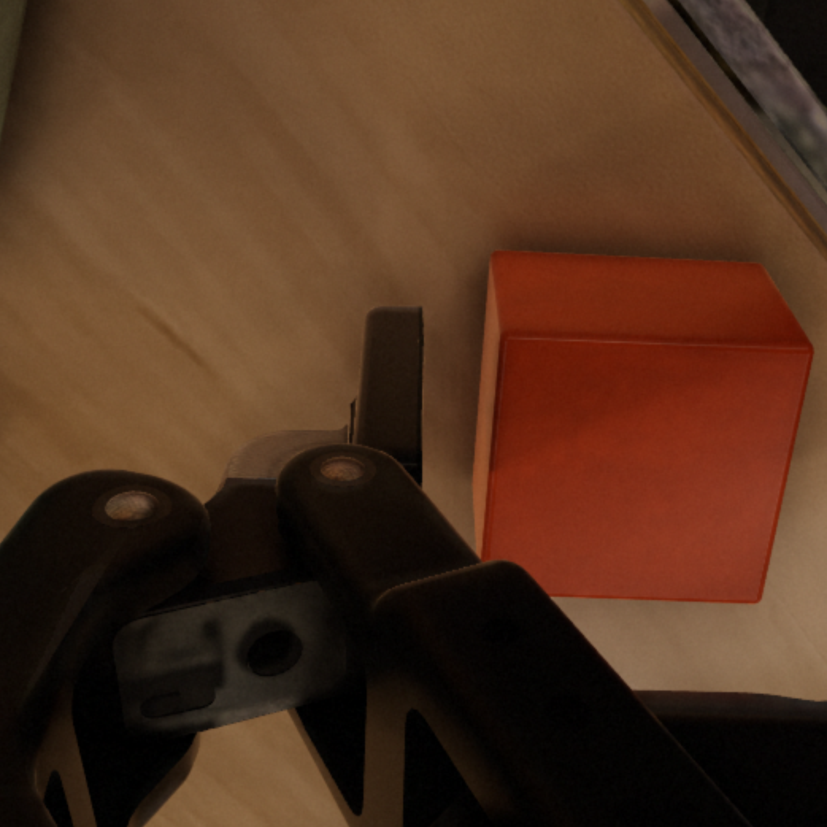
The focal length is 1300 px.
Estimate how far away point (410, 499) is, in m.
0.111
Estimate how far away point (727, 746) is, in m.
0.090
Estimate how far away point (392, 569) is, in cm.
10.2
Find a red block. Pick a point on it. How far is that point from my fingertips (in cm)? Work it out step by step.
Where the fingertips would meet: at (647, 373), depth ≈ 16.7 cm
Red block: at (607, 386), depth ≈ 14.9 cm
Ahead = object depth − fingertip depth = 14.9 − 16.7 = -1.8 cm
Right of the fingertips ≈ -0.8 cm
Down from the fingertips ≈ 0.2 cm
Straight-line distance = √(ahead² + right² + down²) = √((-1.8)² + (-0.8)² + 0.2²) = 2.0 cm
